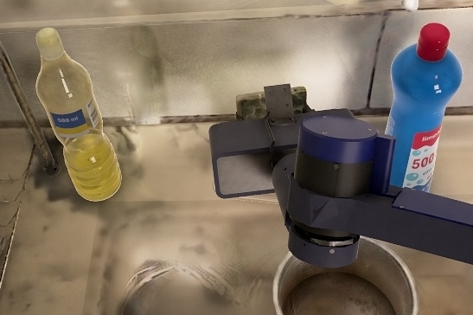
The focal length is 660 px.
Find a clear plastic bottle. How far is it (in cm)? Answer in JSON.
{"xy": [54, 88], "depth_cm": 68.2}
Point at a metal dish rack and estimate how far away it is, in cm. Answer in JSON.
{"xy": [29, 115], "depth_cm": 77.9}
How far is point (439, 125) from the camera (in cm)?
69.3
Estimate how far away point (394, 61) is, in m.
0.662
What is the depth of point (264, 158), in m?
0.607
